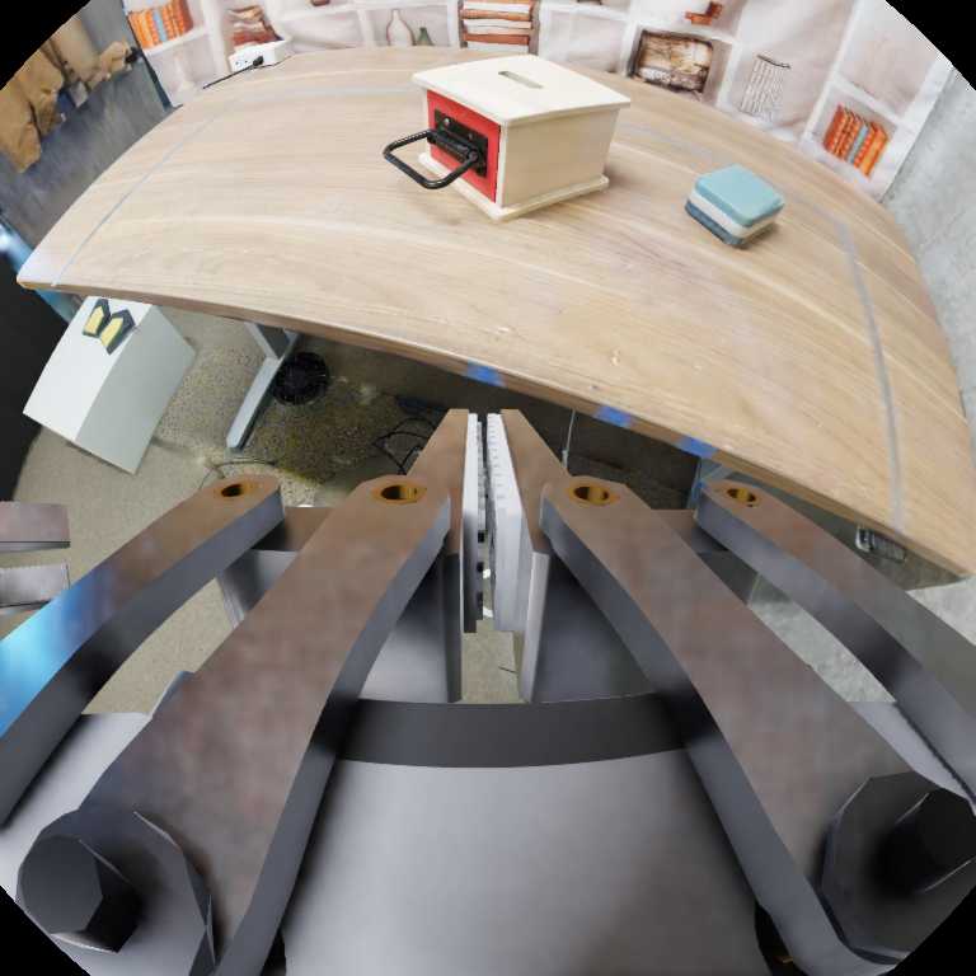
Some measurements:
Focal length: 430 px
The small teal case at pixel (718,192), left or right of the fingertips, and how much?
A: right: 0.242 m
B: left: 0.242 m
-> A
Which way should the end effector shift to line up with the light wooden box at pixel (564,153), left or right?
A: right
B: left
-> A
alignment move for the wooden drawer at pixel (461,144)?
A: left: 0.014 m; up: 0.199 m
B: left: 0.014 m; down: 0.199 m
-> A
Pixel (644,298) — how much sideways and how much up or down to line up?
A: right: 0.141 m; up: 0.055 m
B: right: 0.141 m; down: 0.055 m
C: left: 0.141 m; down: 0.055 m
D: left: 0.141 m; up: 0.055 m
-> A
whats the distance gripper tips -> pixel (586,386)
A: 0.801 m
B: 0.110 m
C: 0.413 m
D: 0.213 m
-> D
Relative to my gripper, is pixel (632,295) on the left or the right?
A: left
B: right
-> B
tcp to the light wooden box at pixel (564,153) along the approach axis, how far
A: 0.638 m
B: 0.068 m
C: 0.302 m
D: 0.143 m
-> C
